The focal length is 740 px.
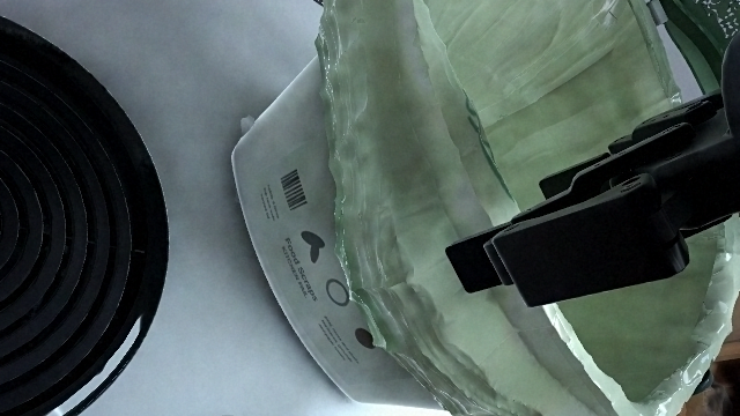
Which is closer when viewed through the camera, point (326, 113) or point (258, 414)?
point (326, 113)

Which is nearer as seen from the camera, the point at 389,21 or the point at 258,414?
the point at 389,21

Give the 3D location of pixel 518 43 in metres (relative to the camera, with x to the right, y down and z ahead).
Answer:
(0.090, -0.100, 0.452)

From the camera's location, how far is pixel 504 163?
19.96 inches

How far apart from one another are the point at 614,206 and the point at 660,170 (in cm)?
3.0

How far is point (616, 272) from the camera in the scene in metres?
0.22

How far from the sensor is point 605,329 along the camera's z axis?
431mm

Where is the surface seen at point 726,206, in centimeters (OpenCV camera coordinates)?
(10.7, -0.1, 22.3)

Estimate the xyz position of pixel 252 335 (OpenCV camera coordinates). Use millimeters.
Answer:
(-74, 81, 469)

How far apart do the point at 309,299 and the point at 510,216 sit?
160 millimetres

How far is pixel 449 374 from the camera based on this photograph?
364 mm

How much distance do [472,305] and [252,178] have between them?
0.586 ft

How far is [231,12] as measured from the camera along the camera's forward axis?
0.54 m

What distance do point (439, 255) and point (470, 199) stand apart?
31 mm

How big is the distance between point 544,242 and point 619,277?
2.5cm

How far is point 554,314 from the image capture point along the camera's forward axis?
0.33 m

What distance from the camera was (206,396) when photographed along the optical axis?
17.21 inches

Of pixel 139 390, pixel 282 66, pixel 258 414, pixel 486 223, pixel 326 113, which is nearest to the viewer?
pixel 486 223

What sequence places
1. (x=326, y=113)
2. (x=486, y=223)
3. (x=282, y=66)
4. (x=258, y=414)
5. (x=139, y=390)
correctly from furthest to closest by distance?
(x=282, y=66)
(x=258, y=414)
(x=139, y=390)
(x=326, y=113)
(x=486, y=223)

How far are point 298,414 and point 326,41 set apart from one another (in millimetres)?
239

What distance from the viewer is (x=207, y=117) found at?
496 millimetres

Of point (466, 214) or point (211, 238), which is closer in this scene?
point (466, 214)

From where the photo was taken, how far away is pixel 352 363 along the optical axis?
45.6 centimetres
